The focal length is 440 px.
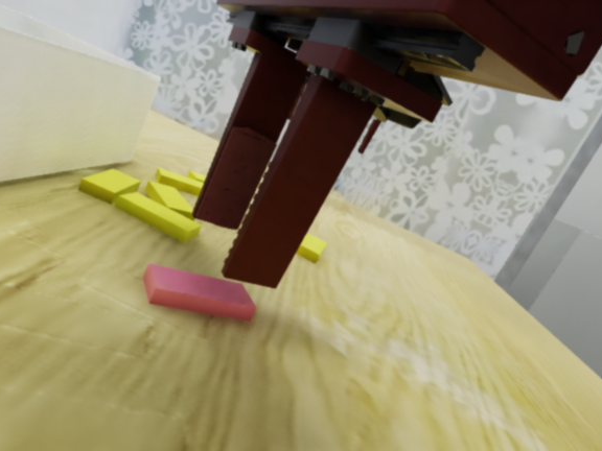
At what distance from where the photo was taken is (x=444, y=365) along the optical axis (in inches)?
9.68

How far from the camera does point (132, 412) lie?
11.3 centimetres

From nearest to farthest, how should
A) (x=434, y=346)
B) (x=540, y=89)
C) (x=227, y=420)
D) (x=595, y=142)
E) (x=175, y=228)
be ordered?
1. (x=540, y=89)
2. (x=227, y=420)
3. (x=175, y=228)
4. (x=434, y=346)
5. (x=595, y=142)

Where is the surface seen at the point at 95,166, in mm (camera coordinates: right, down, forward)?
(-141, -41, 293)

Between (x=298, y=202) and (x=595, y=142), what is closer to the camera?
(x=298, y=202)

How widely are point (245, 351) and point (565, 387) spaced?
24.9 centimetres

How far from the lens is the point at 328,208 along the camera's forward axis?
0.568 metres

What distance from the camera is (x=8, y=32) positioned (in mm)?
166

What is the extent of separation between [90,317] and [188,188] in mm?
202

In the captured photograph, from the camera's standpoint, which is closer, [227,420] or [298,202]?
[227,420]

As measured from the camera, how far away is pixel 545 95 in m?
0.107

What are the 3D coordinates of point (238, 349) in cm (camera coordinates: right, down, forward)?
(-2.4, 4.7, 16.5)

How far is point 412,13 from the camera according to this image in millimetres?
90

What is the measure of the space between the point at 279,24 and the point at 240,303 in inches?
4.34

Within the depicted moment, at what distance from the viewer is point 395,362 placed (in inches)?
8.66

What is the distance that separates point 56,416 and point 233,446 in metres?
0.046

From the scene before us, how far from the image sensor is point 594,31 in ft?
0.328
